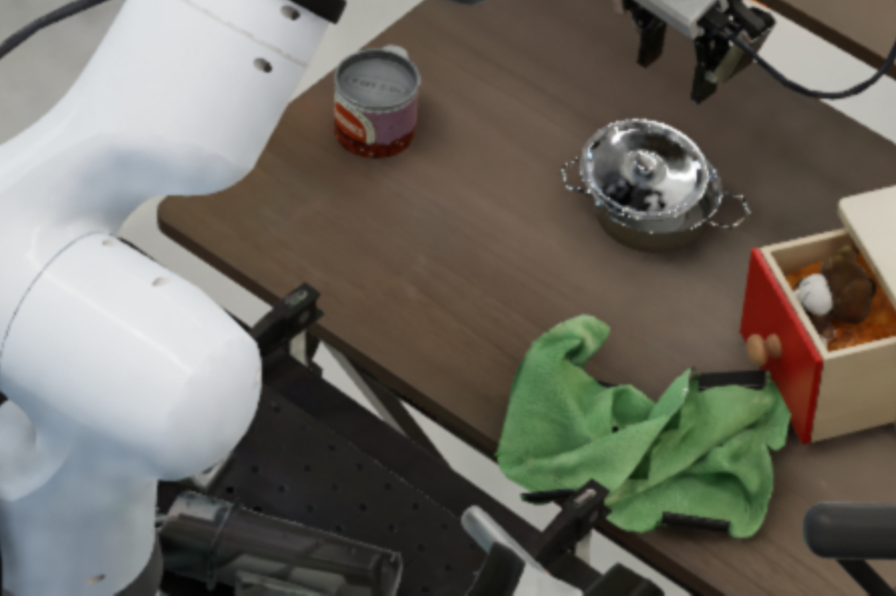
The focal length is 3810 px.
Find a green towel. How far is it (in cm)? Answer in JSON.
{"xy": [683, 470], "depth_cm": 269.6}
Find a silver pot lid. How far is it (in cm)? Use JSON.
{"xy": [617, 154], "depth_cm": 289.9}
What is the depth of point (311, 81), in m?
4.012
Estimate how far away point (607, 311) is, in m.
2.824
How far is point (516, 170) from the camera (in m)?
2.932
